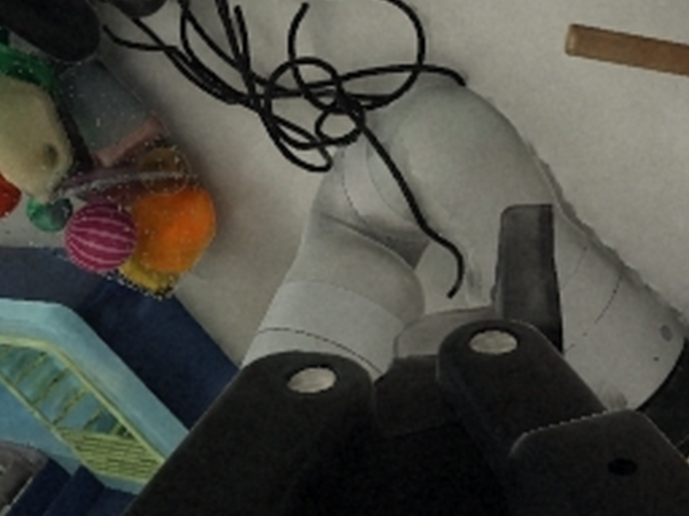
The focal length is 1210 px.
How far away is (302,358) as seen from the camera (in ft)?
0.406

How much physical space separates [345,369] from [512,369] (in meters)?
0.017

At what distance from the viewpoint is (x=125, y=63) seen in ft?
2.515

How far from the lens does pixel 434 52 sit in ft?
1.983

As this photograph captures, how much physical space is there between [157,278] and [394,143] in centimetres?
33.8

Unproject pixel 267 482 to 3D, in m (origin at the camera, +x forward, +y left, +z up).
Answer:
(0.105, 0.006, -0.019)

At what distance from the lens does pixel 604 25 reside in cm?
52.9

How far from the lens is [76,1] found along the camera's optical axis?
0.704 m

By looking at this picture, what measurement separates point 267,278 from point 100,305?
0.141m

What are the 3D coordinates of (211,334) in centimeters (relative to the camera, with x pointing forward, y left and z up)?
(102.4, 10.9, -6.4)

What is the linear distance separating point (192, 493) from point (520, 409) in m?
0.030

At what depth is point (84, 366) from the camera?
909 mm

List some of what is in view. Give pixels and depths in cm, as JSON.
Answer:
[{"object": "toy sink dish rack", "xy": [92, 447], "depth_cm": 104.6}]

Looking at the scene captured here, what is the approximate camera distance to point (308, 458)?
111 mm

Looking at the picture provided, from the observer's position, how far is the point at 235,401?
117mm
